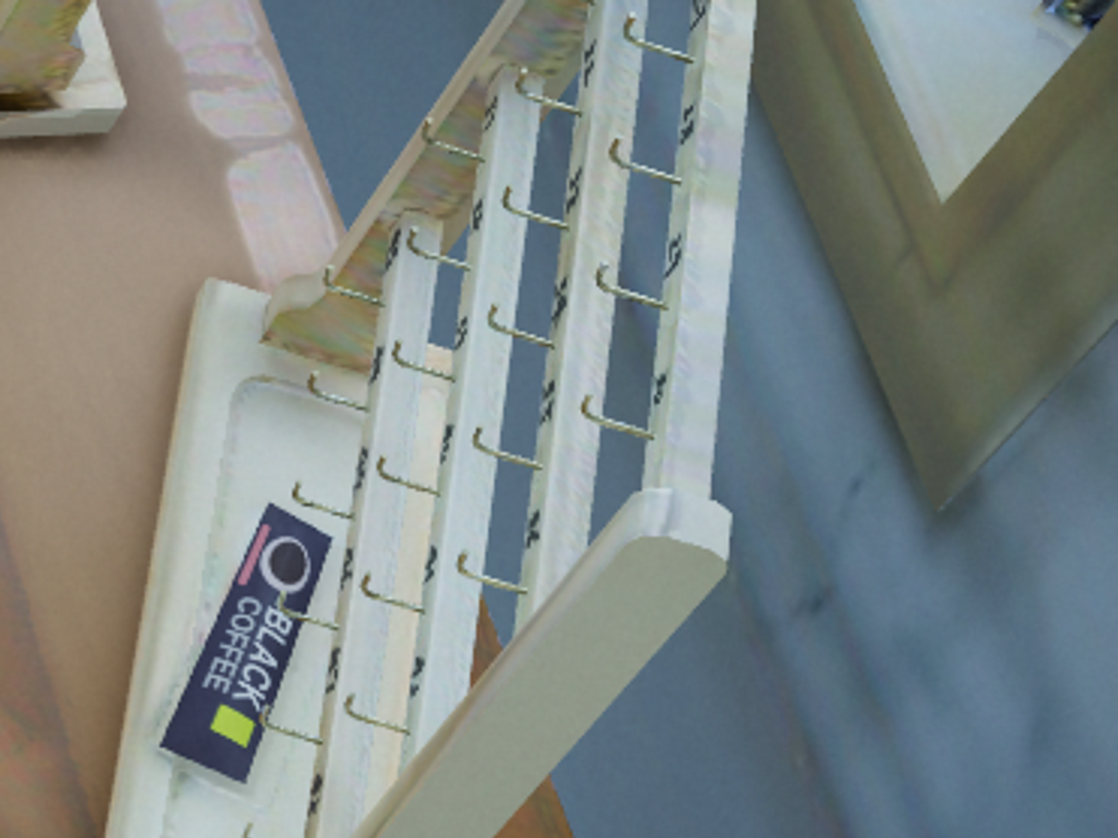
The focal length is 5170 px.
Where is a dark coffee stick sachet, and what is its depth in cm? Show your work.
Location: (221, 737)
Edges: (214, 624), (289, 657)
Size in the image = sqrt((289 - 214)^2 + (657 - 624)^2) = 82 px
Actual size ≈ 2.6 cm
Distance = focal length * actual size / size in the image = 5170 * 2.6 / 82 = 163.9 cm
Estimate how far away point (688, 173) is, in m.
1.35
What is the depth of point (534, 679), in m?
1.34
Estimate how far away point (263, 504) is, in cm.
169.4
